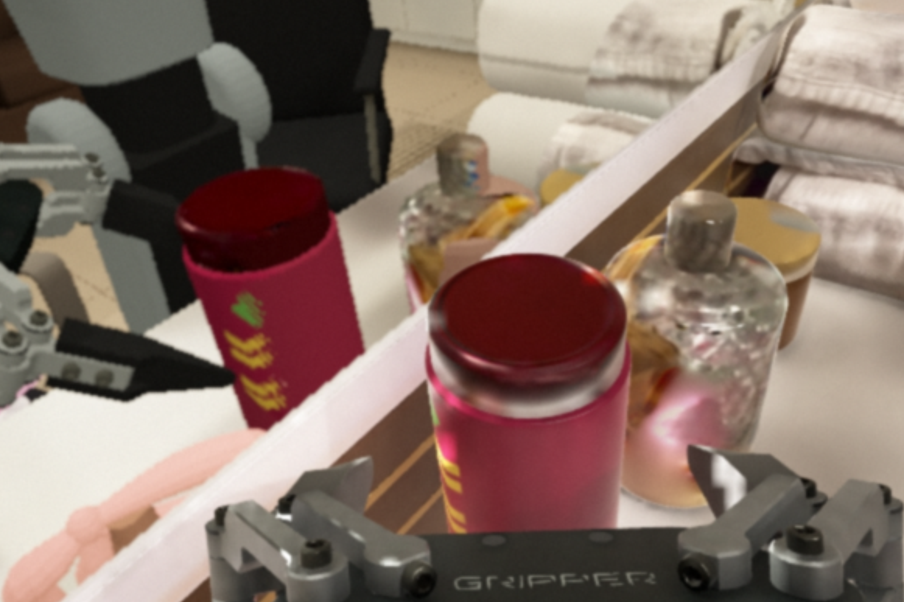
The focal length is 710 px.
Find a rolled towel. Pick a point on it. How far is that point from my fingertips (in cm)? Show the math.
Where the fingertips would meet: pixel (525, 446), depth ≈ 22.9 cm
Rolled towel: pixel (831, 97), depth ≈ 46.6 cm
Forward = object depth - fingertip depth = 46.6 - 22.9 = 23.7 cm
Right of the fingertips ≈ 22.9 cm
Down from the fingertips ≈ -17.2 cm
Total distance = sqrt(forward^2 + right^2 + down^2) = sqrt(23.7^2 + 22.9^2 + (-17.2)^2) = 37.2 cm
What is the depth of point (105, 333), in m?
0.176
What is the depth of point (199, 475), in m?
0.215
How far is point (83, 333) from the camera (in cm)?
17.2
